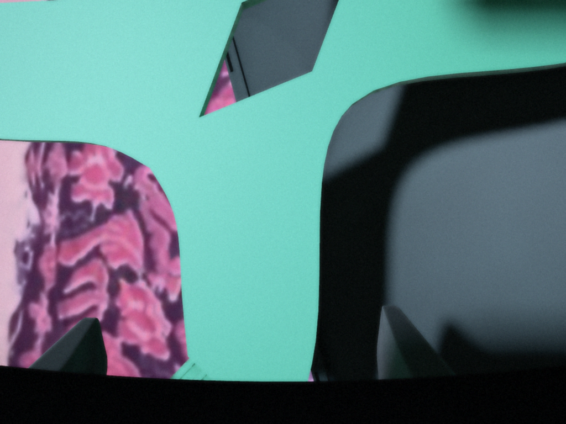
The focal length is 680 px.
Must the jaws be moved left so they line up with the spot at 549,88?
No.
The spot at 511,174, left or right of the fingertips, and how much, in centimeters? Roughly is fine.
Right 7 cm.
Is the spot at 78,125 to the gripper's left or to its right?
Left.
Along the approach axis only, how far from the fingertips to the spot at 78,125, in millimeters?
30 mm.
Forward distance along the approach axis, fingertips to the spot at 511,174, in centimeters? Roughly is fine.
7 cm.
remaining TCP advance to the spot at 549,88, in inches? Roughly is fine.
3 in.
